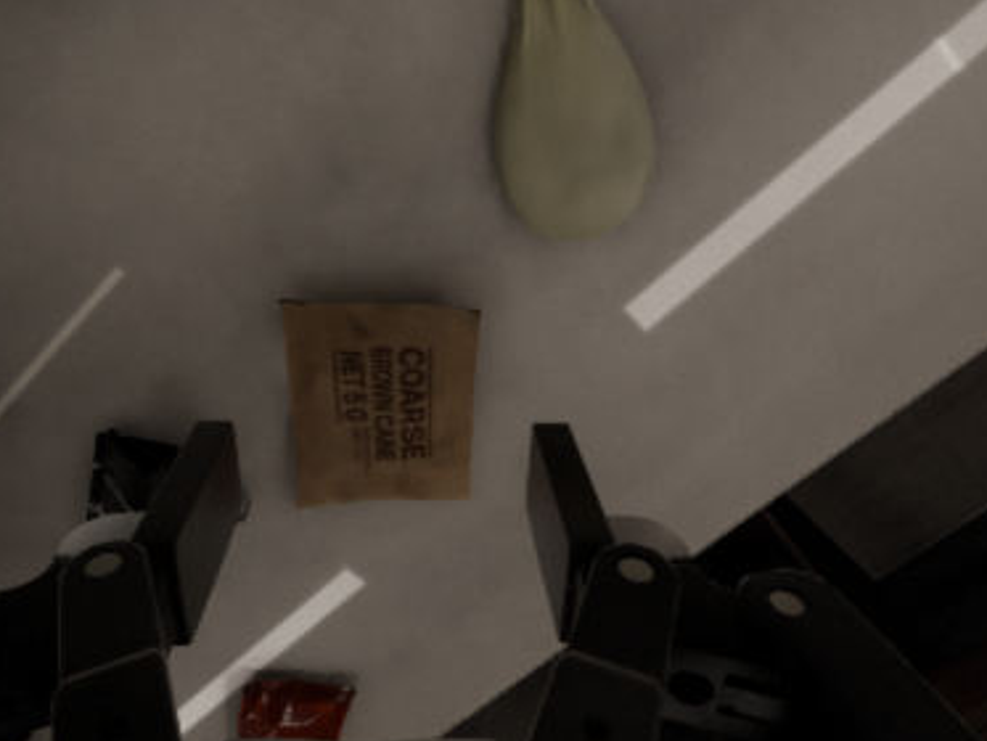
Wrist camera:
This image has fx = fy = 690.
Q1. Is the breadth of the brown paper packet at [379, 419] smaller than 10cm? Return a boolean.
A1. true

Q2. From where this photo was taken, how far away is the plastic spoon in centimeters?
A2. 14.9

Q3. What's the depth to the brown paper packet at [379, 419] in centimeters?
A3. 17.7

